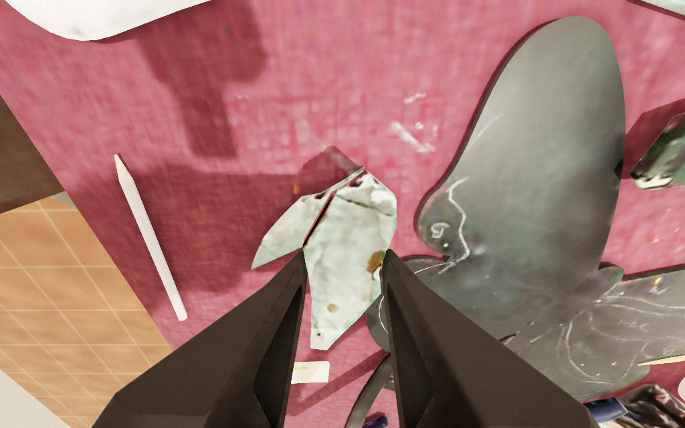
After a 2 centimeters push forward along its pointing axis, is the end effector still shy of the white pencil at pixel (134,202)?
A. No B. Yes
B
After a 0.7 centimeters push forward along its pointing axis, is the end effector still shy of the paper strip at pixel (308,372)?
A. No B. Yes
B
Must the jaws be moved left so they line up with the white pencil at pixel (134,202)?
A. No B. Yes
B
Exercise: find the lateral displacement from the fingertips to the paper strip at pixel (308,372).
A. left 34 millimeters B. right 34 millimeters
A
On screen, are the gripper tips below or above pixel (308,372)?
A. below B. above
B
